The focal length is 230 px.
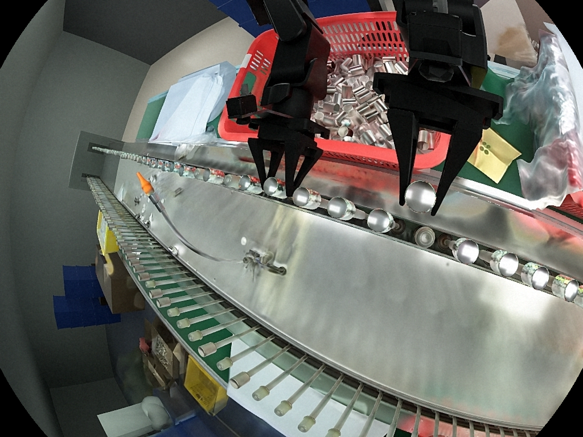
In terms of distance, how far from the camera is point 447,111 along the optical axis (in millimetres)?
115

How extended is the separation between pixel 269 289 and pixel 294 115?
1.411ft

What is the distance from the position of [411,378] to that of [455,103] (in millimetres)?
504

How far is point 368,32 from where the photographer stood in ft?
1.243

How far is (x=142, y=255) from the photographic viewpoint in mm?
714

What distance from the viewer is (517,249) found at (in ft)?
0.864

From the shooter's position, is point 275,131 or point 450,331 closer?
point 275,131

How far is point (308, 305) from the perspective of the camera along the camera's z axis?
493 mm

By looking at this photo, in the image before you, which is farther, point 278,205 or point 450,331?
point 278,205

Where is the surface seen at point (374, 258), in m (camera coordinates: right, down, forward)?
(0.165, 0.079, 0.420)

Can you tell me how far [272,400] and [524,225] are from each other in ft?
2.852

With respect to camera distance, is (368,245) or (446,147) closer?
(446,147)

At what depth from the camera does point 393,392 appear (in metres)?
0.356

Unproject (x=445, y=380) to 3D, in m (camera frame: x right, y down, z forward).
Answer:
(0.322, 0.340, 0.306)

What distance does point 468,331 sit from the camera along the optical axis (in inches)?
11.87

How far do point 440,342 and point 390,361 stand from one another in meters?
0.114

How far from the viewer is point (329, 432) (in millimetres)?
256
